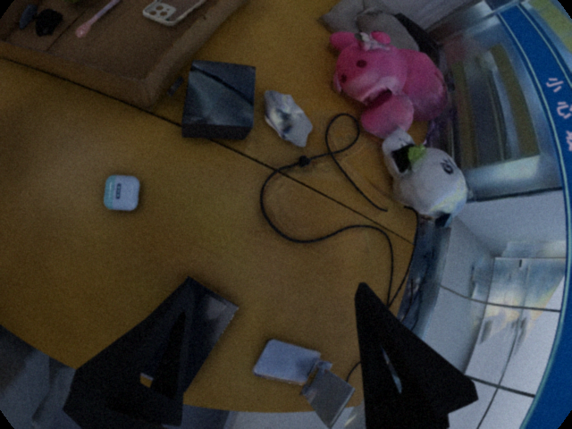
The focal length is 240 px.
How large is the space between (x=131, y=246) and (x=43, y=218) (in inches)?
5.80

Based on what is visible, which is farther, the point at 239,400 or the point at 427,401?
the point at 239,400

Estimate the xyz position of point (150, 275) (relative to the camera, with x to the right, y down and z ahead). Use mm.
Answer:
(-176, 80, 270)

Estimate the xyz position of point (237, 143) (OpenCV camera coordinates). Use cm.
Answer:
(-7.1, -10.3, 33.1)

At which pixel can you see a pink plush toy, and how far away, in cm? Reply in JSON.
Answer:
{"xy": [400, 96], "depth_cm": 38.5}

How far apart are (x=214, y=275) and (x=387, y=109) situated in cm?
40.4

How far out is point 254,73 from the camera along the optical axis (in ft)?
0.97

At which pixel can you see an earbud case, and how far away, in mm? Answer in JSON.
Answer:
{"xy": [129, 188], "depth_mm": 247}

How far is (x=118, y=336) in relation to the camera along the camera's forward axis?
0.24 metres

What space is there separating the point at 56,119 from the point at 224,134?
268 mm

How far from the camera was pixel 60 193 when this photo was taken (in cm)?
21.8

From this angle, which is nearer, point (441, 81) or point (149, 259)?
point (149, 259)

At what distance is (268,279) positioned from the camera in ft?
1.11

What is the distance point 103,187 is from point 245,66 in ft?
0.84

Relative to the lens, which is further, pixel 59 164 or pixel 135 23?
pixel 135 23

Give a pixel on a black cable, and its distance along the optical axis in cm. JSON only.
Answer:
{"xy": [305, 161], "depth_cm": 35.1}

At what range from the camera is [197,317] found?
0.878ft

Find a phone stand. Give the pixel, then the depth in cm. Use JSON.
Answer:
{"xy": [308, 361], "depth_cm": 35.0}

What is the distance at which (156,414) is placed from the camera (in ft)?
0.21

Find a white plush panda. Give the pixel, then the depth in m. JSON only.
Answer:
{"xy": [424, 171], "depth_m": 0.373}

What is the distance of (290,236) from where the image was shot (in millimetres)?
358

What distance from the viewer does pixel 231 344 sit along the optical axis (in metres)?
0.31

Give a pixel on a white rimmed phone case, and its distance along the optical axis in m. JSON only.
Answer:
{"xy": [172, 18], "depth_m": 0.281}
